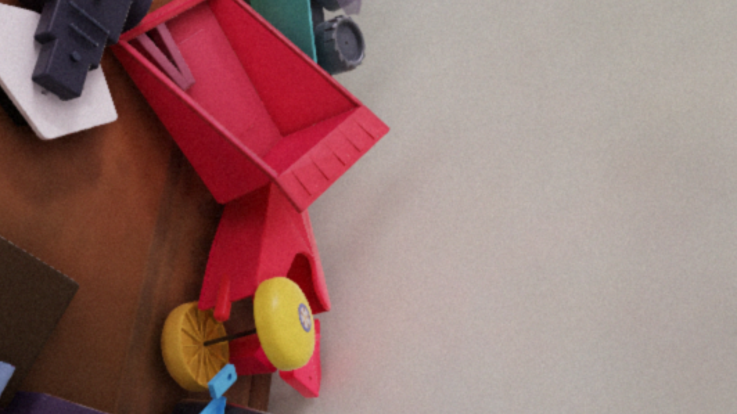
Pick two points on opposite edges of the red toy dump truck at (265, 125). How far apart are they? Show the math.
True span ≈ 18.6 cm
Edges: (156, 9), (326, 189)
Span in pixels = sqrt((326 - 156)^2 + (189 - 9)^2) = 248 px
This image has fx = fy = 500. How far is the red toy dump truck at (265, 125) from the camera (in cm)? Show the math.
Depth = focal length * true span / span in pixels = 500 * 18.6 / 248 = 37.5 cm
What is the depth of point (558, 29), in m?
0.523
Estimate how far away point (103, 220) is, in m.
0.354
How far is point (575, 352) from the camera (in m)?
0.420
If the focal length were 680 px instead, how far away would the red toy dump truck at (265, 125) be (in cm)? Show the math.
Depth = focal length * true span / span in pixels = 680 * 18.6 / 248 = 51.0 cm
